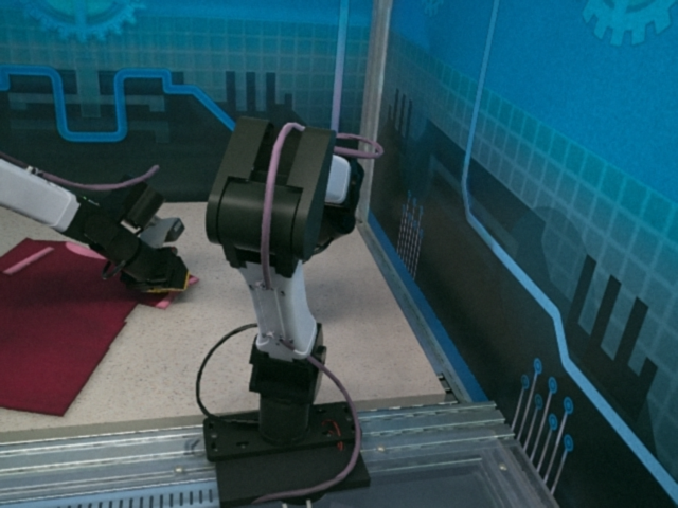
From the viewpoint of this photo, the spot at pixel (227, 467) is 76 cm away.
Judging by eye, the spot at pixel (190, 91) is 137 cm from the camera.
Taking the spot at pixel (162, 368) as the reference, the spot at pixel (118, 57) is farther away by 37 cm.
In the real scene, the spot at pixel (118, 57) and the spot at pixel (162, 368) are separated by 71 cm, point to point.
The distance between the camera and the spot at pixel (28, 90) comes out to 130 cm.
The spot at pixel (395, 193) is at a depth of 135 cm.
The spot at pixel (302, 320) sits 70 cm from the camera.
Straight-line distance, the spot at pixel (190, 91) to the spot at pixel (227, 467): 88 cm.
